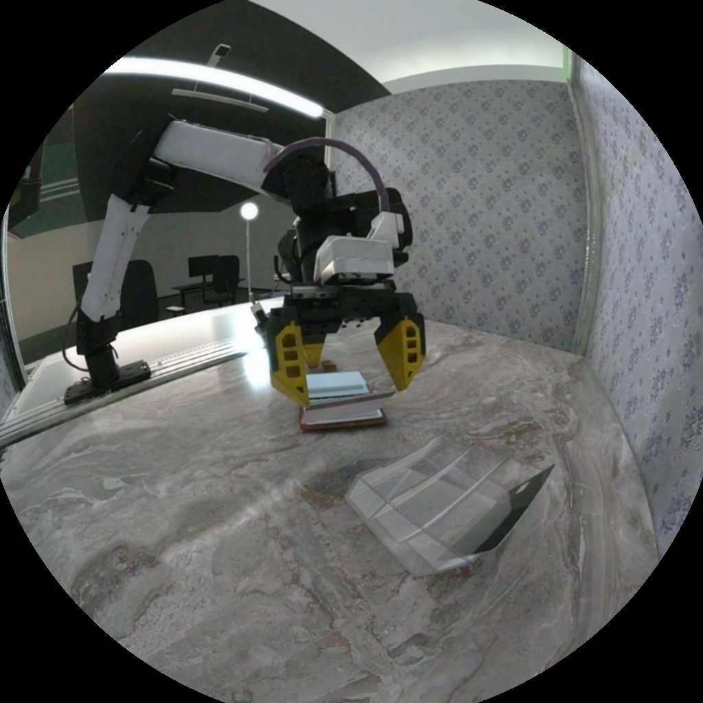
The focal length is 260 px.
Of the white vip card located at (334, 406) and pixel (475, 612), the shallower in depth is pixel (475, 612).
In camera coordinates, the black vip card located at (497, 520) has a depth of 111 millimeters.
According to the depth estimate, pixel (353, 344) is 584 millimeters from the camera.
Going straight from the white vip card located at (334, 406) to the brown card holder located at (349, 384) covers 146 millimeters.
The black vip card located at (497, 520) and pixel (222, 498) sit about 214 millimeters from each other.
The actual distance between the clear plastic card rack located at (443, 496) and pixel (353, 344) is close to 436 millimeters.
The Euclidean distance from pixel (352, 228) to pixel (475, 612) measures 350 millimeters.
